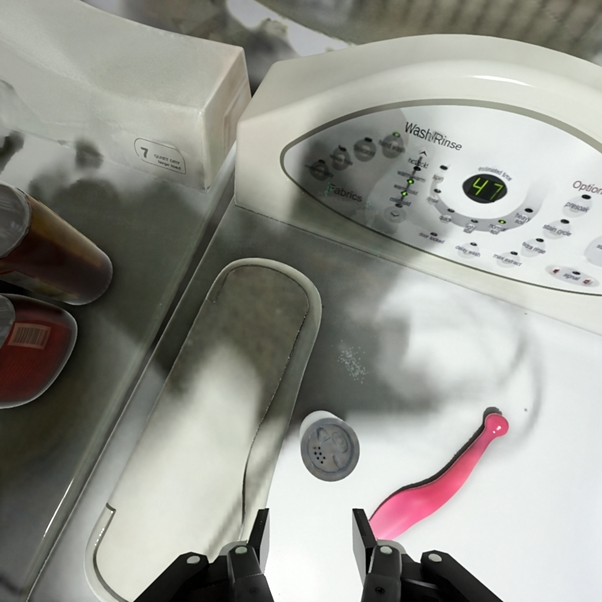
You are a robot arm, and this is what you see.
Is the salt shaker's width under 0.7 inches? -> nope
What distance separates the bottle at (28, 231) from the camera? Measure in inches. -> 9.4 inches
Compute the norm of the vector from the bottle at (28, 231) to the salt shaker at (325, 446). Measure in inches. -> 10.4 inches
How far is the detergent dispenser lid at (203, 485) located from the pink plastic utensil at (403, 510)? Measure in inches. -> 6.9 inches
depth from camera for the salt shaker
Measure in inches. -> 8.9 inches
